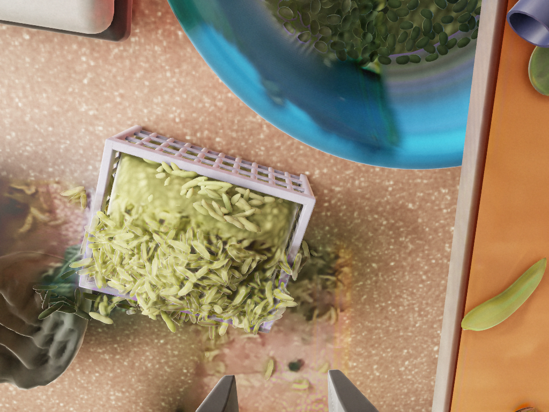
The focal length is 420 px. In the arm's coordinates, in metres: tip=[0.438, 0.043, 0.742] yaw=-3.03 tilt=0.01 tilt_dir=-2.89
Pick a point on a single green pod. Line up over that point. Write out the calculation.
Single green pod: at (502, 306)
Spot straight below the gripper: (265, 103)
Error right in the picture ≈ 0.098 m
Error up in the picture ≈ -0.025 m
Picture right, in the arm's axes = (cos(yaw), sin(yaw)) = (cos(-3.03), sin(-3.03)) = (-0.994, -0.111)
Picture up, in the arm's axes = (-sin(yaw), cos(yaw)) = (0.111, -0.994)
Move = error right × picture right + error up × picture up = 0.098 × (-0.994, -0.111) + (-0.025) × (0.111, -0.994) = (-0.100, 0.014) m
New position = tip + move = (0.438, 0.043) + (-0.100, 0.014) = (0.338, 0.057) m
Length of the move = √((-0.100)² + 0.014²) = 0.101 m
Lined up before the move (within 0.02 m)? 0.101 ≥ 0.02, so no
